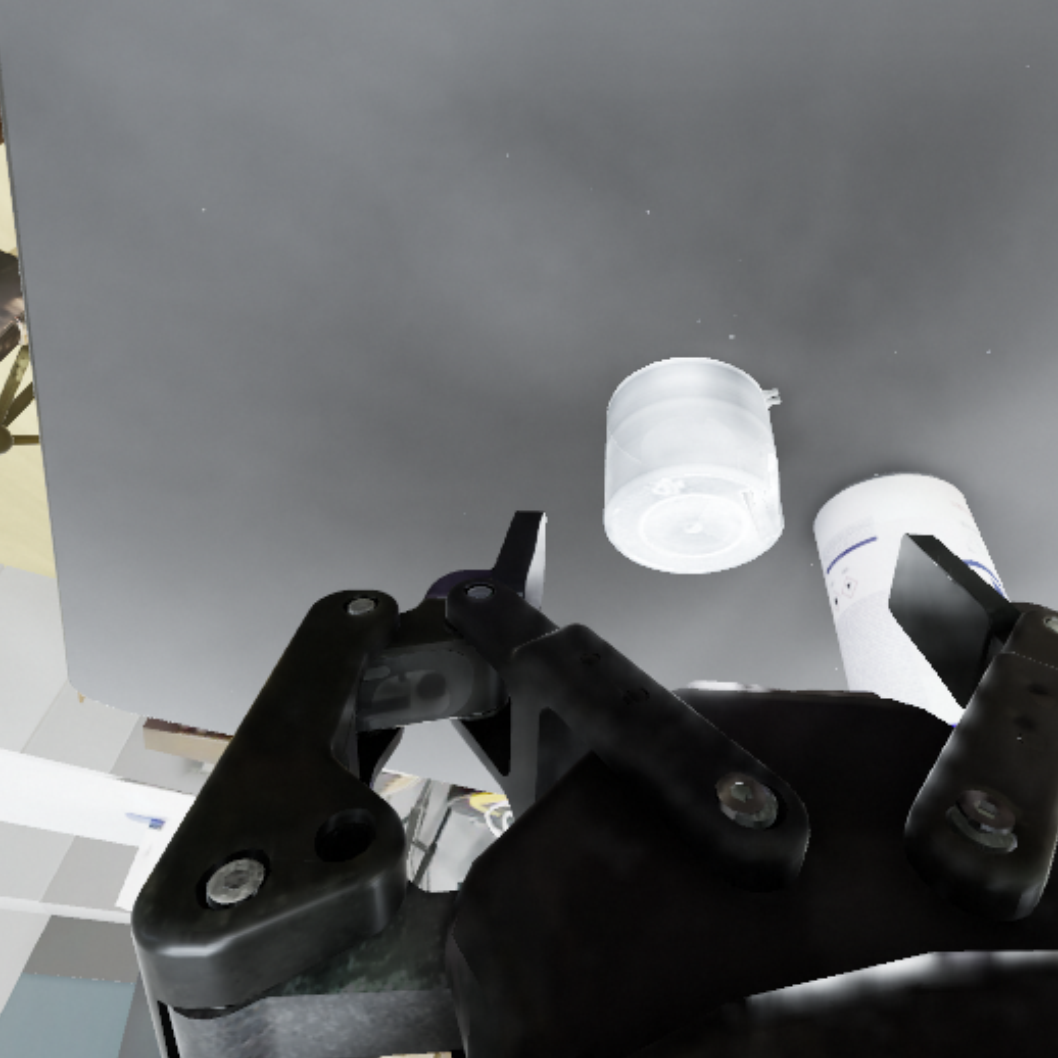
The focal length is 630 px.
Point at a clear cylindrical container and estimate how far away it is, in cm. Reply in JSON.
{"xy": [693, 440], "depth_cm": 18.9}
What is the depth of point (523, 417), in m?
0.241
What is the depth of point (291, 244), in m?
0.193
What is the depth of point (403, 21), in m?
0.148
